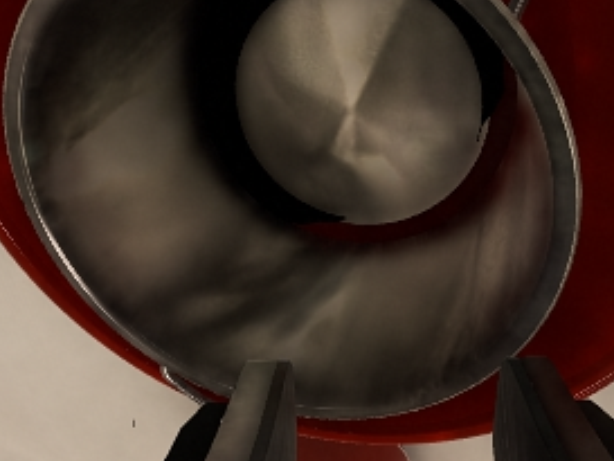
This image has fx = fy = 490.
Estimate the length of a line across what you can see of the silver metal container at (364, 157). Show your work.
Physical size ≈ 9.2 cm
Opposite edges: (8, 157), (578, 157)
Size in the image = 578 - 8 = 570 px
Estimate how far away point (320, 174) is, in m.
0.151
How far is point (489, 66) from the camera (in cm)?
12.6
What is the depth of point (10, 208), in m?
0.117
